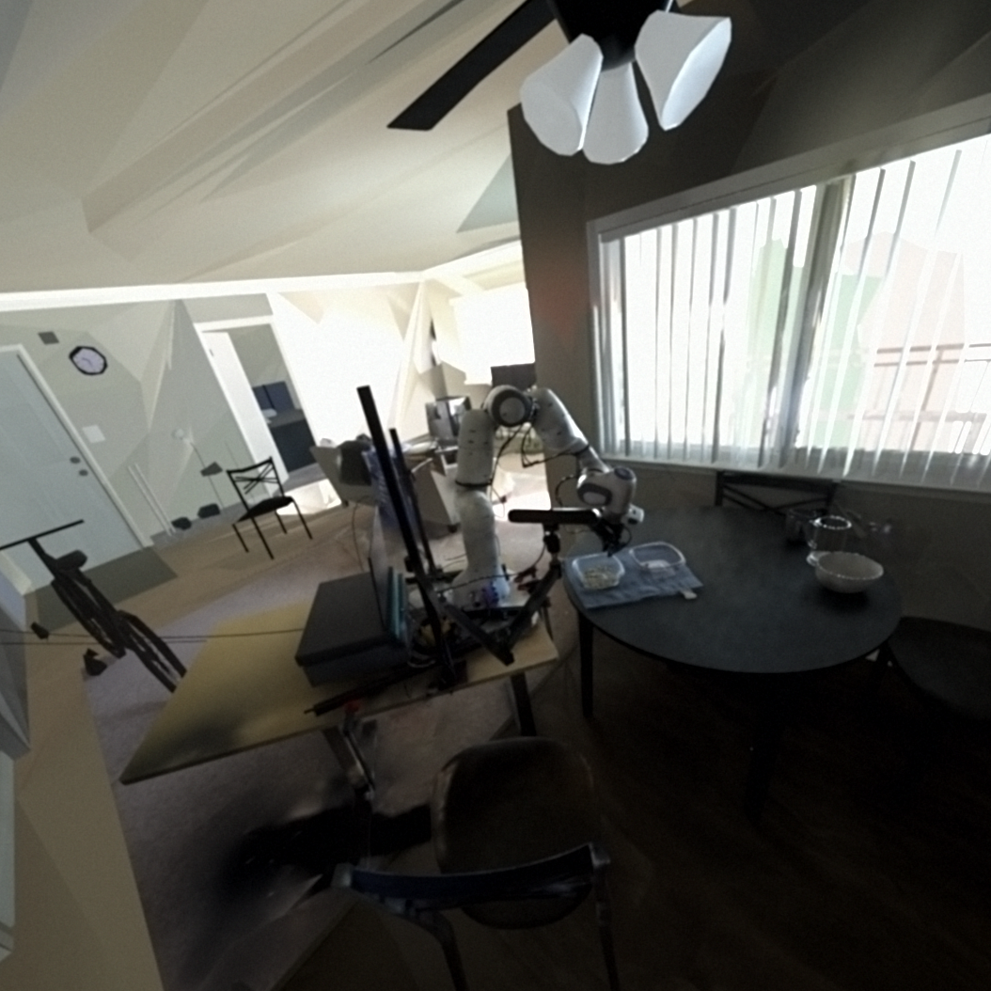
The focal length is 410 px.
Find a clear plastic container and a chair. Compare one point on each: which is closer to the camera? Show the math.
Clear plastic container: pixel (658, 568), depth ≈ 144.9 cm
Chair: pixel (551, 846), depth ≈ 104.5 cm
Comparison: 104.5 < 144.9
Closer to the camera: chair
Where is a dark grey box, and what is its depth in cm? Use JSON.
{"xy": [367, 610], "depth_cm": 133.3}
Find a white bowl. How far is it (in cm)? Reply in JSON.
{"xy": [848, 569], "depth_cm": 134.6}
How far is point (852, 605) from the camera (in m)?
1.25
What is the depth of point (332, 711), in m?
1.16
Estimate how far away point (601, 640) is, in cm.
231.1
